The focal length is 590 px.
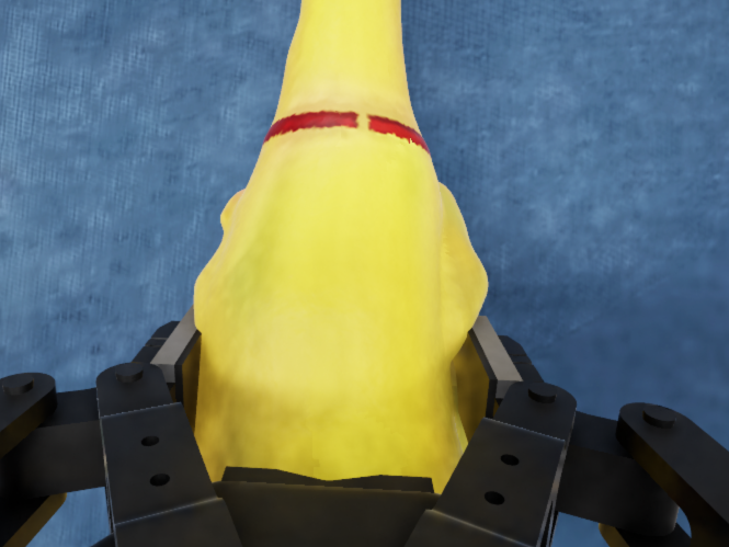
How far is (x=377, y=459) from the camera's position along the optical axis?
114 mm

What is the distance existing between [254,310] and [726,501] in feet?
0.273

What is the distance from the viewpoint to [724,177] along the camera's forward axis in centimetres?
24.8

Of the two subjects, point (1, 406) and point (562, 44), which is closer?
point (1, 406)

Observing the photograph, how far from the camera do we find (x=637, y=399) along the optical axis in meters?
0.242

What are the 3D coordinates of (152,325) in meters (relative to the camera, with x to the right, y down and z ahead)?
(-0.088, 0.021, 0.238)

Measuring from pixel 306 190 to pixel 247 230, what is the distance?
0.65 inches

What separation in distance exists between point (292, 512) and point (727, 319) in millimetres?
226

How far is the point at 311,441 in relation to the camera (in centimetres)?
11.4

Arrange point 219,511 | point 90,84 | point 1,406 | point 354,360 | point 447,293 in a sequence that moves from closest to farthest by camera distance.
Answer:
point 219,511 → point 1,406 → point 354,360 → point 447,293 → point 90,84

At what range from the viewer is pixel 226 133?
0.243 meters

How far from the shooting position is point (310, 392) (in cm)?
11.6

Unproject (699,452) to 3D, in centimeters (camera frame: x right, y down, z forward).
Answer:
(5.3, 2.8, 9.8)

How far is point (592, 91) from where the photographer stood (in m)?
0.248

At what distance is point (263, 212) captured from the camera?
12.9cm

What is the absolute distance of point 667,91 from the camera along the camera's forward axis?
0.249 metres

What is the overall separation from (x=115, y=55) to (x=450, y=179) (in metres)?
0.153

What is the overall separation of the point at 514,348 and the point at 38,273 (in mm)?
197

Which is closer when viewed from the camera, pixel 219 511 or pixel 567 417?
pixel 219 511

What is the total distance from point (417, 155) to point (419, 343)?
0.044 meters

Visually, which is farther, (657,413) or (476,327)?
(476,327)

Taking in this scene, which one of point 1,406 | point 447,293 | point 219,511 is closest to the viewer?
point 219,511

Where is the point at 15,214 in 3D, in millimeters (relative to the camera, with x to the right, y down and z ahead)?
(-148, -25, 239)
